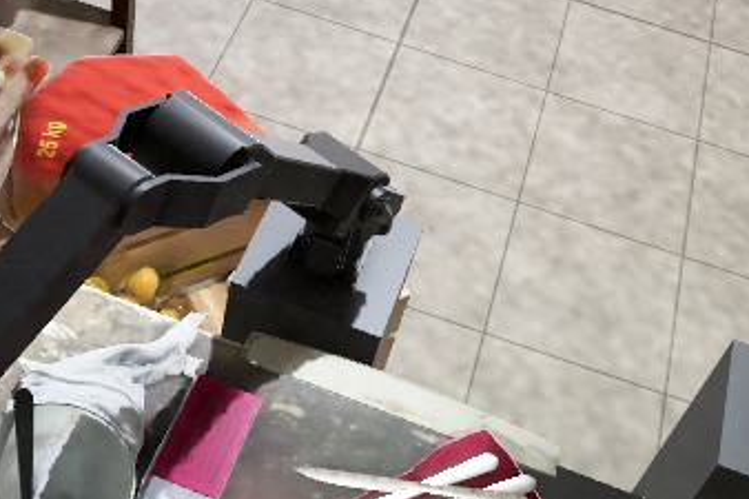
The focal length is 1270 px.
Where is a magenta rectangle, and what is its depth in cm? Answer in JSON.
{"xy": [209, 460], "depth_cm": 95.8}
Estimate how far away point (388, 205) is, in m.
1.056
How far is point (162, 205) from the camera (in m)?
0.744
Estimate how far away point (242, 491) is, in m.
0.965
